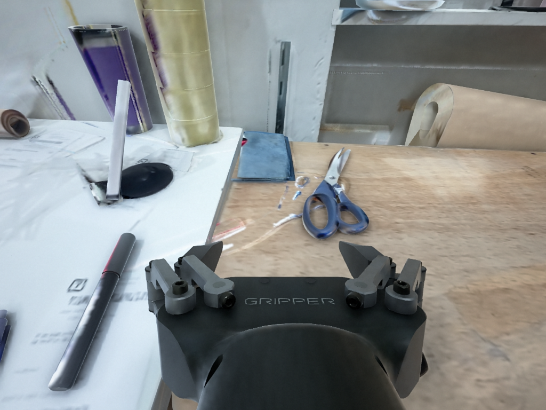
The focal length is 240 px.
Estimate the distance that separates the dark grey marker @ (81, 336) and the point at (177, 87). [centimetres] 34.1 centimeters
Measured from the camera, is the dark grey marker @ (81, 336) farther than the phone stand @ (142, 179)? (Y/N) N
Pick the nearer of the point at (544, 389) and the blue-handled scissors @ (324, 194). the point at (544, 389)
Estimate the distance from the camera to the flat blue slab @ (255, 164). [centimetres] 38.0 centimeters
